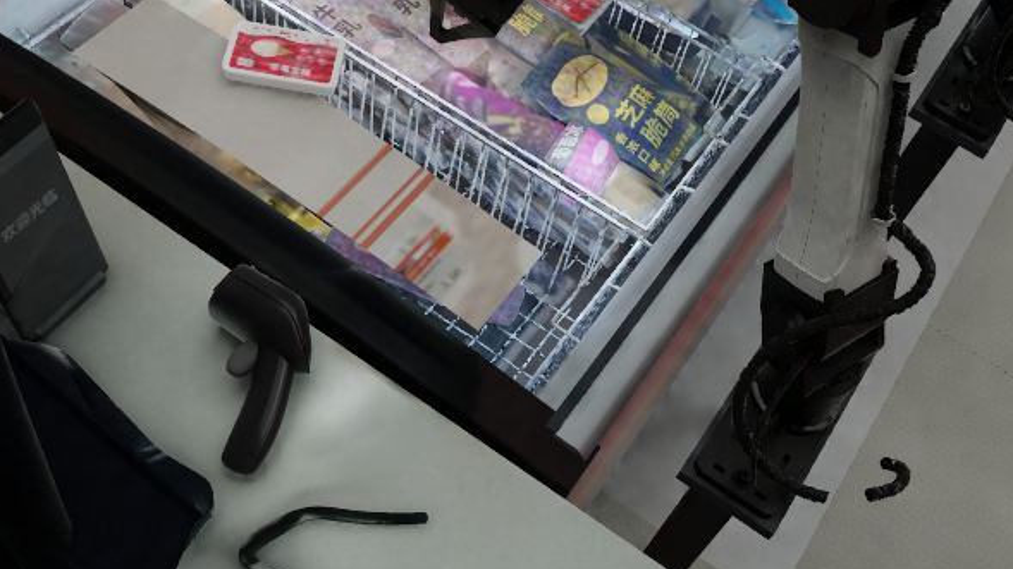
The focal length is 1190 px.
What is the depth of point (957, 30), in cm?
244.4
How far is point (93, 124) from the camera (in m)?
0.959
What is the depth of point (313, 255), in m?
0.934
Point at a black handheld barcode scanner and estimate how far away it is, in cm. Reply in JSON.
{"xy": [281, 334], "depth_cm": 82.4}
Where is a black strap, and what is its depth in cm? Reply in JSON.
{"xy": [246, 552], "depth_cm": 78.7}
